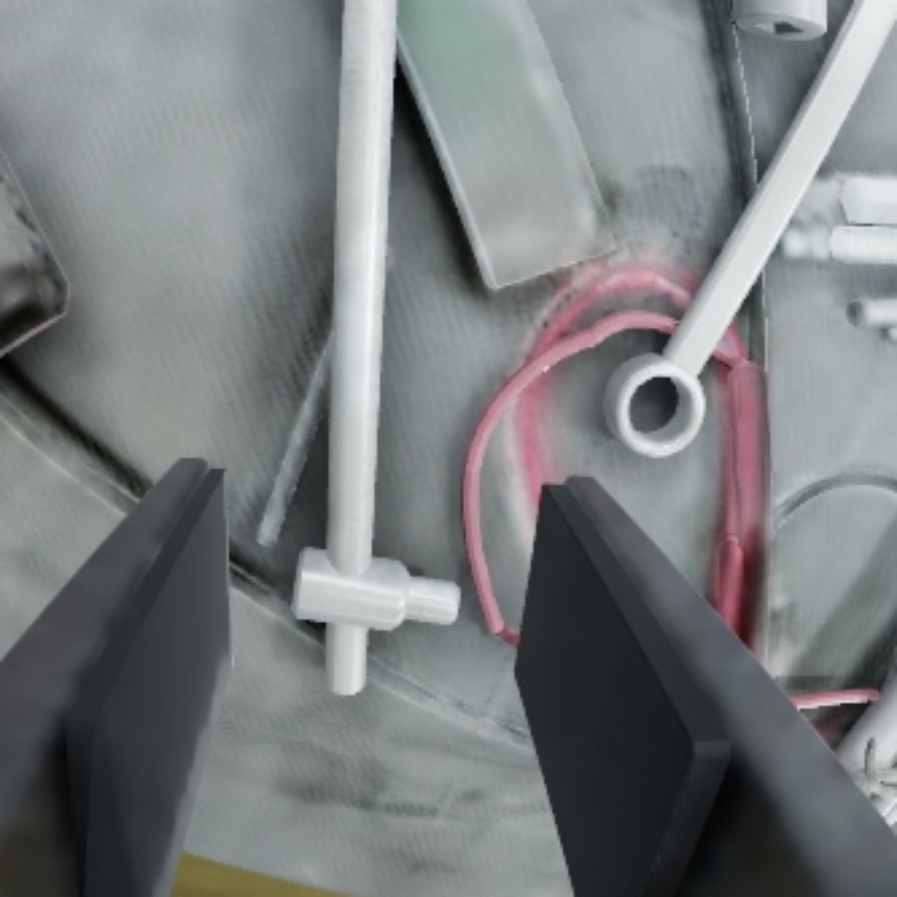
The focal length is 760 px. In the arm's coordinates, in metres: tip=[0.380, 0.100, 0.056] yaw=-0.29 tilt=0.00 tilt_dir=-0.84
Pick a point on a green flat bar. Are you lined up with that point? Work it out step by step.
Green flat bar: at (548, 195)
Spot straight below the gripper: (377, 439)
Offset right in the picture ~ 0.029 m
Offset up in the picture ~ 0.051 m
Picture right, in the arm's axes = (cos(yaw), sin(yaw)) = (cos(-0.29), sin(-0.29)) = (0.958, -0.286)
Picture up, in the arm's axes = (-sin(yaw), cos(yaw)) = (0.286, 0.958)
Move = offset right * picture right + offset up * picture up = 0.029 * (0.958, -0.286) + 0.051 * (0.286, 0.958) = (0.042, 0.041) m
Goal = tip + move = (0.380, 0.100) + (0.042, 0.041) = (0.422, 0.141) m
Distance to move = sqrt(0.042**2 + 0.041**2) = 0.059 m
Lined up (within 0.02 m)? 0.059 >= 0.02, so no
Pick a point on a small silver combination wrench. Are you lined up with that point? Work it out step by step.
Small silver combination wrench: at (844, 79)
Spot straight below the gripper: (377, 439)
Offset right in the picture ~ 0.092 m
Offset up in the picture ~ 0.087 m
Picture right, in the arm's axes = (cos(yaw), sin(yaw)) = (cos(-0.29), sin(-0.29)) = (0.958, -0.286)
Picture up, in the arm's axes = (-sin(yaw), cos(yaw)) = (0.286, 0.958)
Move = offset right * picture right + offset up * picture up = 0.092 * (0.958, -0.286) + 0.087 * (0.286, 0.958) = (0.113, 0.057) m
Goal = tip + move = (0.380, 0.100) + (0.113, 0.057) = (0.493, 0.157) m
Distance to move = sqrt(0.113**2 + 0.057**2) = 0.127 m
Lined up (within 0.02 m)? 0.127 >= 0.02, so no
